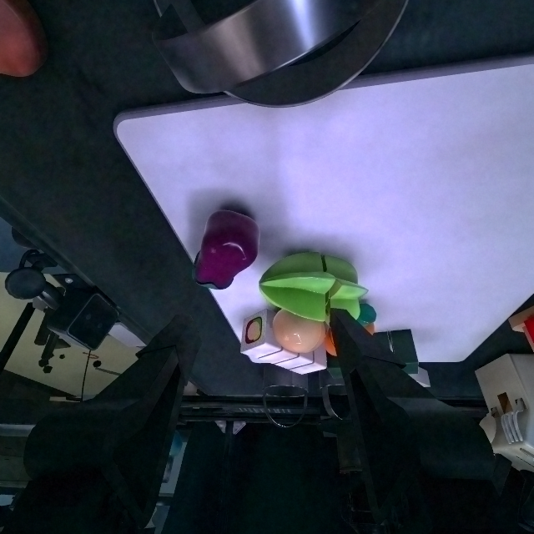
Report the distance the spot at pixel (173,255) lies ahead of the fingertips along the gripper's heading.
A: 2.8 inches B: 4.1 inches
Answer: B
In tool terms, how much left/right and up/down until the tool tip points at the purple eggplant at (231,253)?
A: 0.8 inches right, 0.6 inches up B: 0.8 inches left, 0.6 inches up
Answer: B
Is the spot at pixel (440,83) on the gripper's line, within 2 inches?
A: Yes B: No
Answer: B
What side-to-side motion aligns the claw with the spot at pixel (501,319)?
A: 8.9 inches right B: 8.9 inches left
Answer: A
In the wrist-mounted camera's picture, how far above or below the tool's aim does the spot at pixel (501,319) appear?
A: 3.8 inches down B: 3.8 inches up
Answer: A
How much more must the gripper move forward for its fingers to be level with the purple eggplant at (231,253)?
A: 1.0 inches B: 1.6 inches
Answer: B
How far should the hand move laterally to line up with the spot at pixel (173,255)?
A: 3.0 inches left B: 3.0 inches right
Answer: A
